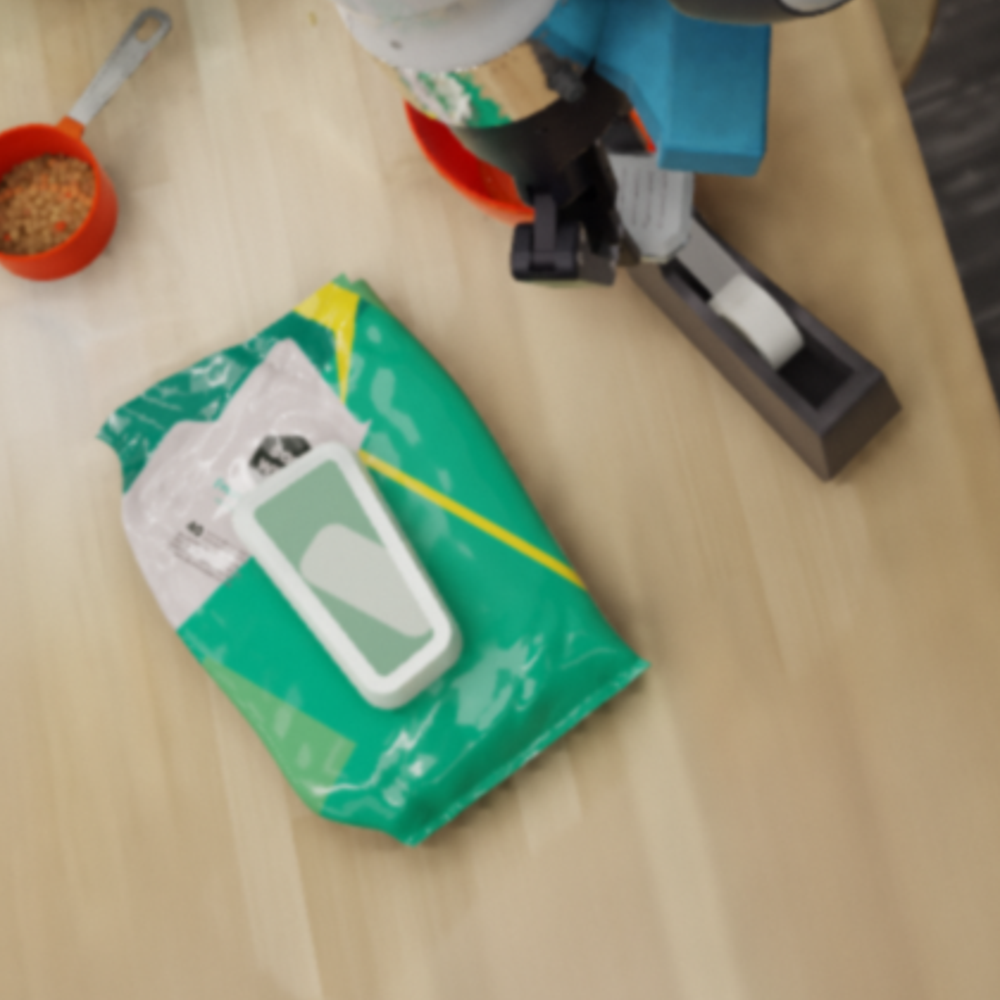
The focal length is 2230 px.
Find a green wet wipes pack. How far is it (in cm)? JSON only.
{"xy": [310, 613], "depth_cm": 101.3}
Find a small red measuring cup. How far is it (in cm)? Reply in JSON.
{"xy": [41, 220], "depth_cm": 113.8}
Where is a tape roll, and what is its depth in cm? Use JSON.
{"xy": [777, 346], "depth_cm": 102.1}
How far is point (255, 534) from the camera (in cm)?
103.3
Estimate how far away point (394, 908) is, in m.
1.022
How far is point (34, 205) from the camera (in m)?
1.140
